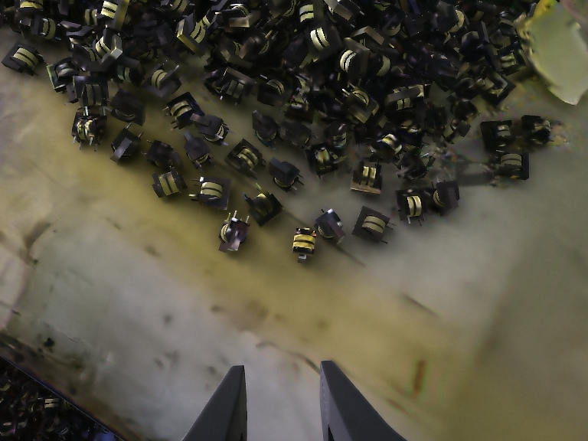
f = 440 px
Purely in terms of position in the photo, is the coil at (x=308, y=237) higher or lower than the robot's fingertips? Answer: In the photo, the coil at (x=308, y=237) appears higher than the robot's fingertips.
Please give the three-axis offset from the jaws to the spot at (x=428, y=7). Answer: Using the gripper's own axes, the move from the fingertips to the spot at (x=428, y=7) is 81 mm right, 89 mm up and 162 mm forward.
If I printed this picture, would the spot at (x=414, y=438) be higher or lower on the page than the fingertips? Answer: In the picture, the spot at (x=414, y=438) appears lower than the fingertips.
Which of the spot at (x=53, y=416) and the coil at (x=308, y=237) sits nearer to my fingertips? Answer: Comparing the spot at (x=53, y=416) with the coil at (x=308, y=237), the fingertips are nearer to the coil at (x=308, y=237).
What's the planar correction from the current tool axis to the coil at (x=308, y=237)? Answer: Aligning the claw with the coil at (x=308, y=237) in the gripper's frame takes 16 mm right and 11 mm down.
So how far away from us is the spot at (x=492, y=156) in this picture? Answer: From the lens, the spot at (x=492, y=156) is about 241 mm away.
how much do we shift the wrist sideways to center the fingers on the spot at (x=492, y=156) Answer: Centering the tool tip on the spot at (x=492, y=156) calls for a sideways translation of 119 mm right.
